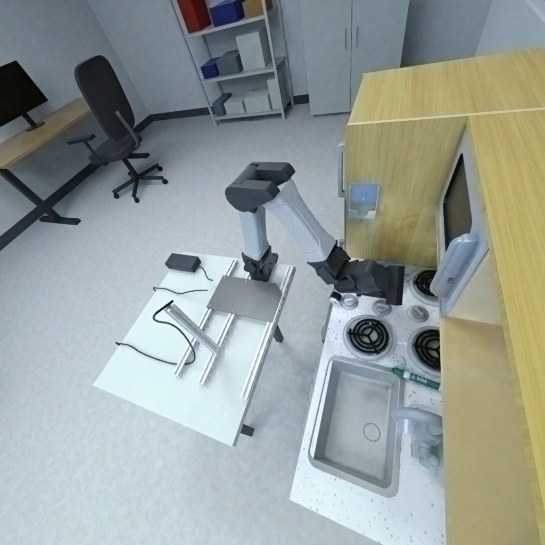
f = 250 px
| farther item, the freezer door at (340, 191) vs the tap spout at (407, 413) | freezer door |
| estimated depth of the microwave door at (456, 260) (m) | 0.383 |
| straight-line distance the tap spout at (407, 413) to the point at (67, 357) (m) | 2.035 |
| point-to-point distance the freezer door at (340, 191)–the microwave door at (456, 260) (m) | 0.437 |
